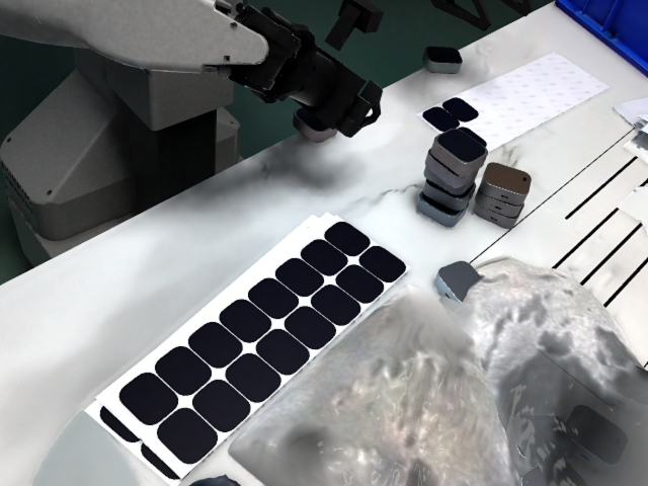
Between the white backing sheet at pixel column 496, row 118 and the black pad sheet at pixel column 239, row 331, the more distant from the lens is the white backing sheet.
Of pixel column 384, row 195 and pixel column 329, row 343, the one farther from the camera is pixel column 384, row 195.
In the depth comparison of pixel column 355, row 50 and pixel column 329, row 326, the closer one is pixel column 329, row 326.
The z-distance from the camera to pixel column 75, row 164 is 132 centimetres.
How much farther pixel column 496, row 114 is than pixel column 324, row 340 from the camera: 32 centimetres.
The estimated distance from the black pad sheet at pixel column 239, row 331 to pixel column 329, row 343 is 10 centimetres.
